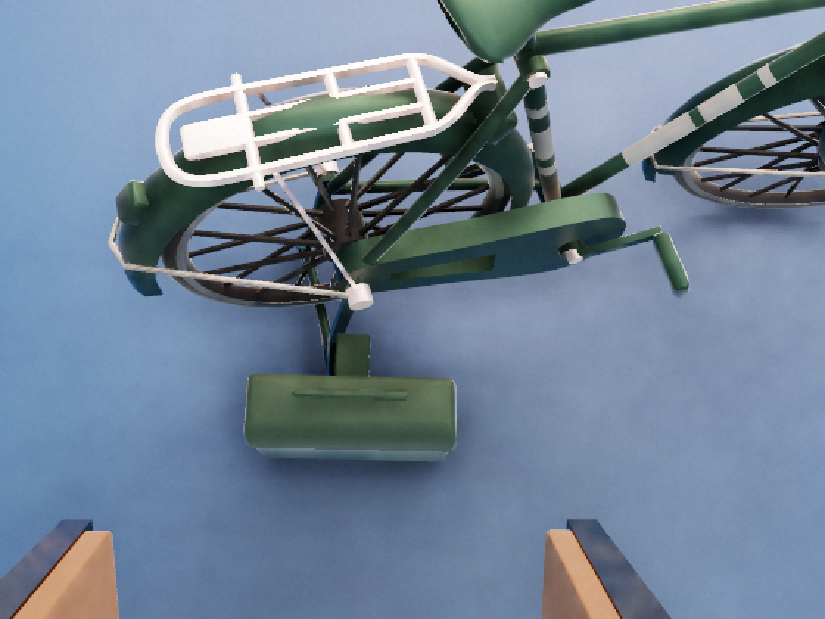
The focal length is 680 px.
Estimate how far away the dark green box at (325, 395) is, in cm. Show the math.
True size ≈ 4.0 cm
Edges: (246, 394), (456, 399)
Size in the image = sqrt((456 - 246)^2 + (399 - 394)^2) = 210 px
Depth = focal length * true size / size in the image = 680 * 4.0 / 210 = 13.0 cm
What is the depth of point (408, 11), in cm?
20.2
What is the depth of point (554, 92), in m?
0.193
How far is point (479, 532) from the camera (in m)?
0.154
